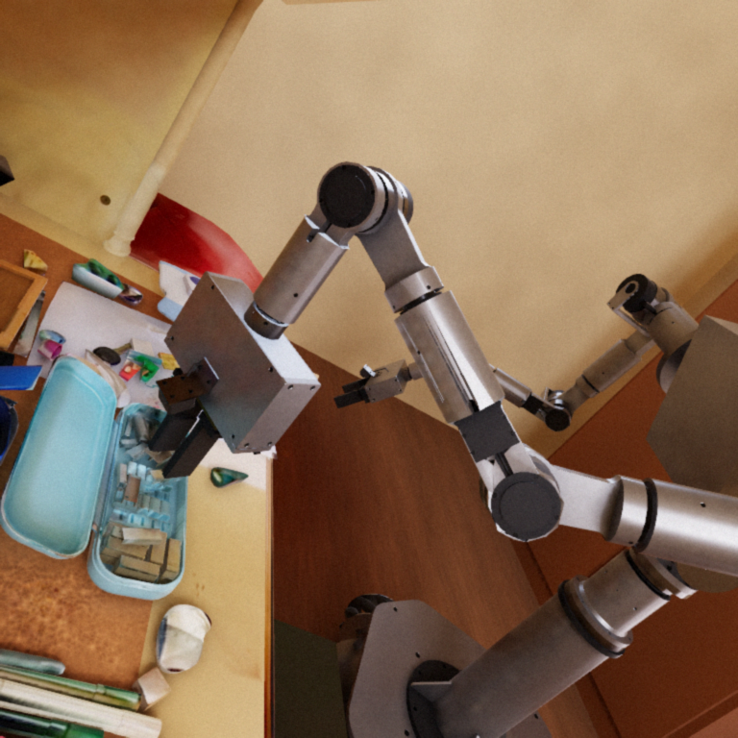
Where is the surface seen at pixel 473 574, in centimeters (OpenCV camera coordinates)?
(41.4, 81.4, 223.9)

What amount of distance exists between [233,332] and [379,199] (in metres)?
0.163

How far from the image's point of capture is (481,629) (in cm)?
199.7

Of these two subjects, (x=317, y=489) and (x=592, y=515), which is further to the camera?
(x=317, y=489)

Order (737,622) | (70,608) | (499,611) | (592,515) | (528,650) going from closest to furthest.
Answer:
(70,608) < (592,515) < (528,650) < (737,622) < (499,611)

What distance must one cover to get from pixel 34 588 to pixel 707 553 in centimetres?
52.8

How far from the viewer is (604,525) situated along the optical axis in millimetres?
498

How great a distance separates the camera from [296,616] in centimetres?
153.1

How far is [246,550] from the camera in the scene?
57.5 cm

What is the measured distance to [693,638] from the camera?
1.827 m

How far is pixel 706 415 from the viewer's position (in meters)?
0.849

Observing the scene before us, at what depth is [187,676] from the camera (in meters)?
0.439

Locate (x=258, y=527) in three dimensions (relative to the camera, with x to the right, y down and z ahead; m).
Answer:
(-0.119, 0.171, 0.611)

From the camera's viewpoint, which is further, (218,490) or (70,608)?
(218,490)

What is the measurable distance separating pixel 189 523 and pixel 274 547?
1.187 m

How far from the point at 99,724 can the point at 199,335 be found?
0.961 feet

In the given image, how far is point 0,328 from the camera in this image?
21.66 inches

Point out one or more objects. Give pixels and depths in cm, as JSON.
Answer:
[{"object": "translucent pen", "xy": [57, 670], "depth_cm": 37.9}, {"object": "white marker", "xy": [91, 717], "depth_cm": 36.6}]
